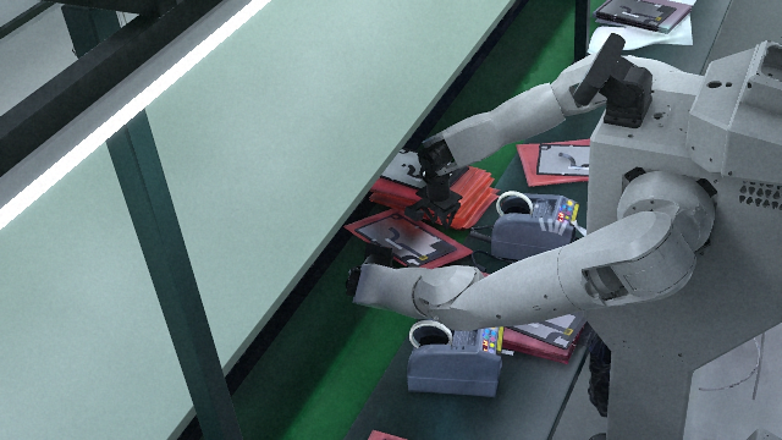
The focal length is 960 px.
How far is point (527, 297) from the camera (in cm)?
162.7
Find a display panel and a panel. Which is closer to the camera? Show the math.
Display panel: pixel (407, 237), depth ~ 247.4 cm
Panel: pixel (651, 17), depth ~ 328.9 cm
Depths: 247.4 < 328.9
Closer to the camera: display panel
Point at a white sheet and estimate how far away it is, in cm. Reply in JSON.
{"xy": [627, 33], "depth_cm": 327.3}
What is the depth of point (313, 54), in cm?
230.6
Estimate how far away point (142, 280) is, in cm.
170.0
